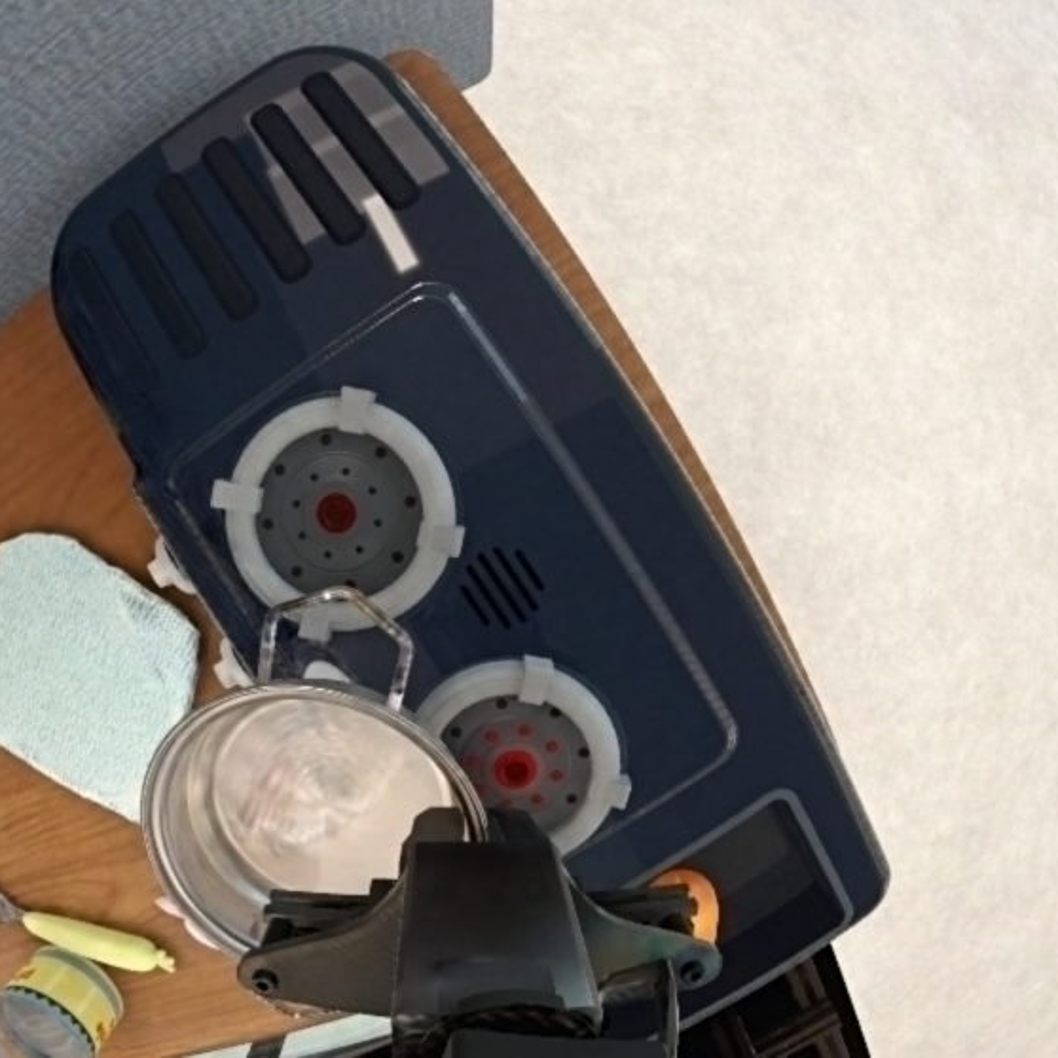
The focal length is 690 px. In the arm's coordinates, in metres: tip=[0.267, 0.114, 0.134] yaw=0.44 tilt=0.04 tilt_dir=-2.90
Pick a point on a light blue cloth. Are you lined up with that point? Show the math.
Light blue cloth: at (40, 628)
Spot straight below the gripper: (474, 767)
Gap right in the image ≈ -0.205 m
Gap up in the image ≈ 0.032 m
Image right, in the arm's axes = (cos(yaw), sin(yaw)) = (cos(0.44), sin(0.44)) = (0.905, 0.426)
Image up, in the arm's axes = (-sin(yaw), cos(yaw)) = (-0.426, 0.905)
Move = gap right × image right + gap up × image up = -0.205 × (0.905, 0.426) + 0.032 × (-0.426, 0.905) = (-0.199, -0.058) m
Target = tip + move = (0.267, 0.114) + (-0.199, -0.058) = (0.068, 0.056) m
Length of the move = √((-0.199)² + (-0.058)²) = 0.207 m
Lined up (within 0.02 m)? 0.207 ≥ 0.02, so no
